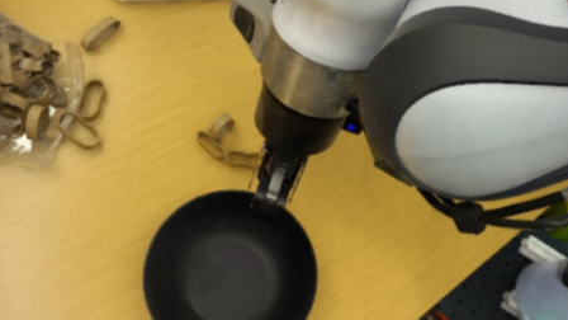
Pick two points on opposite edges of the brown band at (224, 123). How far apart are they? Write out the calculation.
Actual size ≈ 3.2 cm
Endpoints: (213, 135), (231, 117)
Size in the image = √((231 - 213)² + (135 - 117)²) = 25 px
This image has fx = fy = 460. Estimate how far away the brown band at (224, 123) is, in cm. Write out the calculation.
Distance from the camera = focal length · actual size / size in the image = 460 · 3.2 / 25 = 58.9 cm
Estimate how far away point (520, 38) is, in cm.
18.0
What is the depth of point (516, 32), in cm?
18.1
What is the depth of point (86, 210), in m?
0.52
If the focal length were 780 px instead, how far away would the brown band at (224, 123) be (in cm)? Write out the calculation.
Distance from the camera = focal length · actual size / size in the image = 780 · 3.2 / 25 = 99.8 cm
